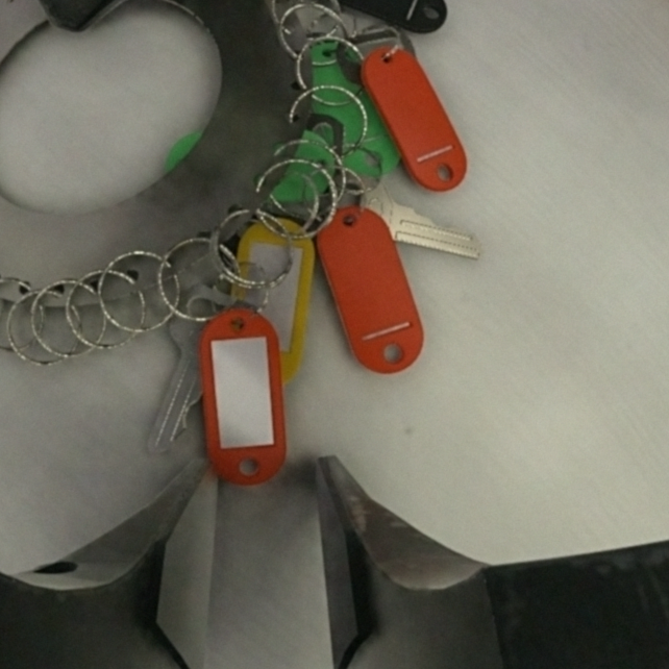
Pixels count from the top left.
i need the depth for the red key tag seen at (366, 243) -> Roughly 152 millimeters from the viewpoint.
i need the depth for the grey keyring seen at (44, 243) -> Roughly 140 millimeters from the viewpoint.
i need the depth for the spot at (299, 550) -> Roughly 148 millimeters from the viewpoint.
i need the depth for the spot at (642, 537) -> Roughly 161 millimeters from the viewpoint.
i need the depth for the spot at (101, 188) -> Roughly 152 millimeters from the viewpoint.
